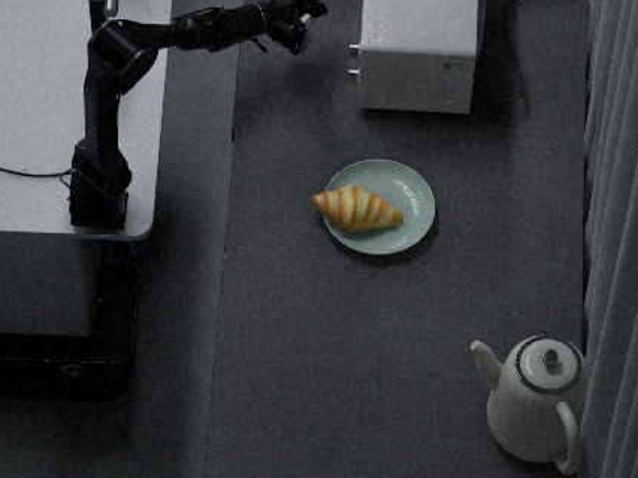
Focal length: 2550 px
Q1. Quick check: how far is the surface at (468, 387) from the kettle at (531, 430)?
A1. Roughly 0.2 m in a straight line.

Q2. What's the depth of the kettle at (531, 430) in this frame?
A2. Maybe 4.1 m.

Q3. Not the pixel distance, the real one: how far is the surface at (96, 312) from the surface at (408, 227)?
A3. Close to 1.0 m.

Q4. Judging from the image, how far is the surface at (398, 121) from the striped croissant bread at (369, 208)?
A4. ~0.2 m

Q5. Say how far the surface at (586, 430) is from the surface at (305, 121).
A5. Around 0.9 m, point to point.

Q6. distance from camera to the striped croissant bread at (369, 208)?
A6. It's roughly 4.3 m from the lens.

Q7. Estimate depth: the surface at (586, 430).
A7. It's 3.9 m away.

